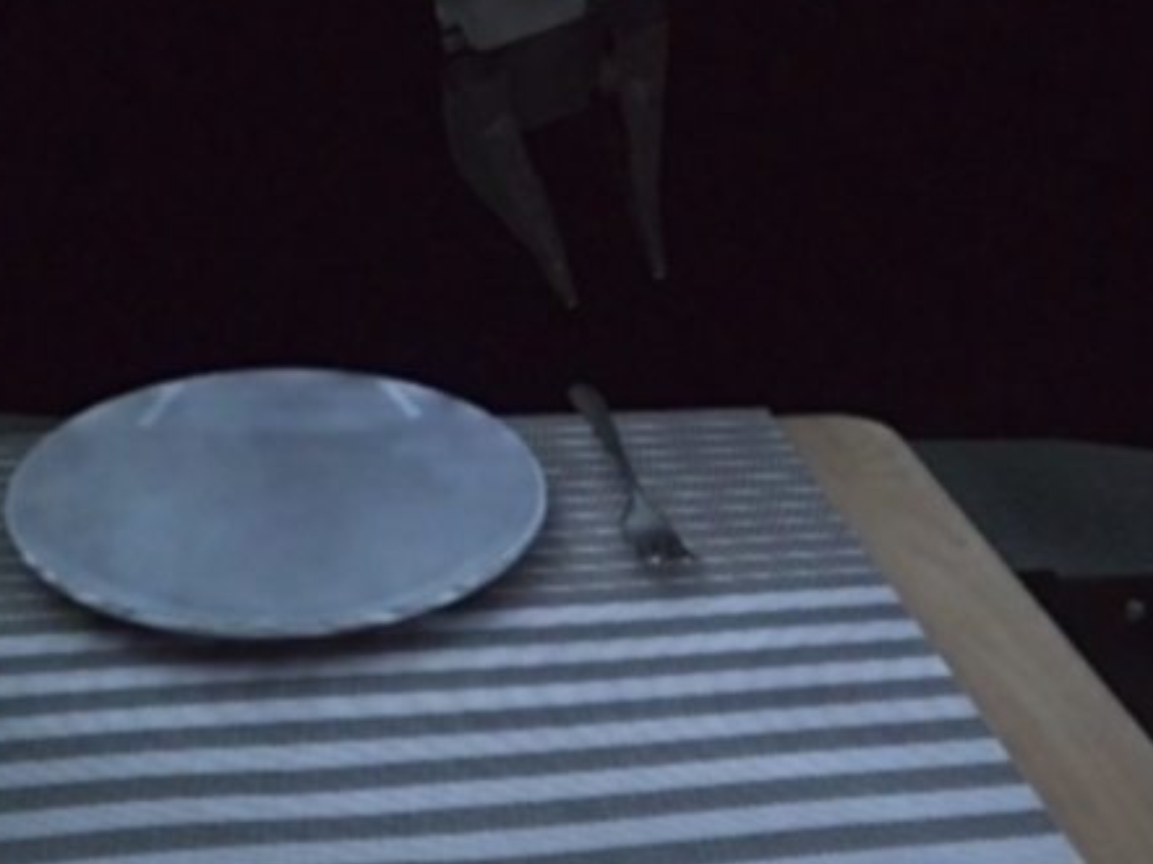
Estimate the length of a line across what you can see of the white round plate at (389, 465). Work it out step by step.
True size: about 20.3 cm
Edge pixels: (3, 503), (545, 503)
Apparent size = 545 - 3 = 542 px
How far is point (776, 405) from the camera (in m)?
1.58
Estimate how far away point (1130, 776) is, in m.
0.48
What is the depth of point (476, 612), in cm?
54.4
